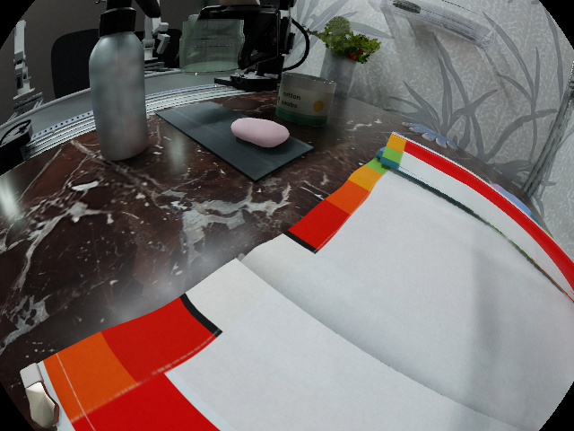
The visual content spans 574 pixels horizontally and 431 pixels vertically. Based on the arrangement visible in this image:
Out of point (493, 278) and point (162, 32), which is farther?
point (162, 32)

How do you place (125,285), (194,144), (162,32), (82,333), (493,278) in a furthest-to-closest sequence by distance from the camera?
(162,32)
(194,144)
(493,278)
(125,285)
(82,333)

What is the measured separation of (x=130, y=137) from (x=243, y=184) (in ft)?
0.370

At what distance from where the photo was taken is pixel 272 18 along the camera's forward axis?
18.5cm

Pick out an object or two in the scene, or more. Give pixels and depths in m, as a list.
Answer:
- dark rectangular board [196,125]: 0.234 m
- clear plastic basket [425,9]: 0.327 m
- potted plant [348,56]: 0.495 m
- silver bottle [125,67]: 0.118 m

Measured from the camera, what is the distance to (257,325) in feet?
0.232

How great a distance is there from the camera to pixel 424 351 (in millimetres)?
72

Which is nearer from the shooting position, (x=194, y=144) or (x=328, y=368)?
(x=328, y=368)

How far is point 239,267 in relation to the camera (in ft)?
0.295

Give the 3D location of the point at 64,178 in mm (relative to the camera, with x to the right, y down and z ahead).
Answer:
(-199, -33, 133)

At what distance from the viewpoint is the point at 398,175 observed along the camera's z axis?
20.4cm

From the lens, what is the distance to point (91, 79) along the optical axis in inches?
4.38

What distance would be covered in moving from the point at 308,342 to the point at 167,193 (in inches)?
5.06

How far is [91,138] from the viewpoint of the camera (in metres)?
0.193

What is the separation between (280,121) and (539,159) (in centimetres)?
74.7

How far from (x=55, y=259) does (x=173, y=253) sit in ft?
0.260

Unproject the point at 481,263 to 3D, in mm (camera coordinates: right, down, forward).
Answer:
(144, 36, 124)

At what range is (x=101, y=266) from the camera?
0.089 meters
